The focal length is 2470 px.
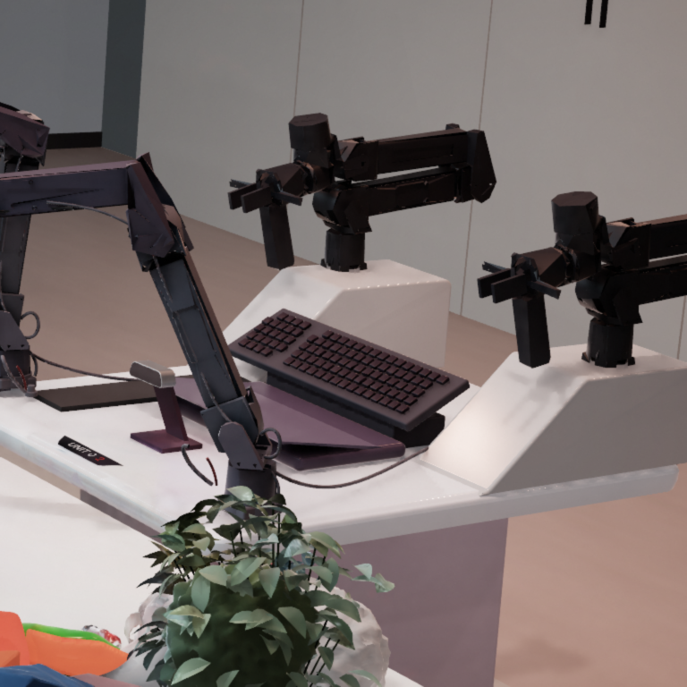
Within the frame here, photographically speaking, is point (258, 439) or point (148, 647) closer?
point (148, 647)

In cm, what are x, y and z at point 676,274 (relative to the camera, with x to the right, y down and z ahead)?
(46.1, -9.6, 341.7)

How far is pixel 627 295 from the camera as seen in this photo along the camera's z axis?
10.976 feet

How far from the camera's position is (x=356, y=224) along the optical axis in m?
3.818

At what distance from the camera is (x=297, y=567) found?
2217mm

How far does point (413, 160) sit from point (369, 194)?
0.099m

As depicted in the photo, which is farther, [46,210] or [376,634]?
[46,210]

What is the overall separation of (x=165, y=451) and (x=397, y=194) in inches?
30.09

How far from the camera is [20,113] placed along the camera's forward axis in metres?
3.408

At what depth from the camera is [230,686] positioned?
212.7cm

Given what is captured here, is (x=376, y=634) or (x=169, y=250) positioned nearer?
(x=376, y=634)

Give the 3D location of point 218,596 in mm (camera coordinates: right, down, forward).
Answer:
(-107, 218, 2129)

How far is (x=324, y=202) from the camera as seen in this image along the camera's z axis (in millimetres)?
3815

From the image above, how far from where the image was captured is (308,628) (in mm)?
2117

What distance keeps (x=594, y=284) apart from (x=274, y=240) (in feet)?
1.976

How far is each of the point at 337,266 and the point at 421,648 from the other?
2.116ft

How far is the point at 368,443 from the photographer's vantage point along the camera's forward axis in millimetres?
3350

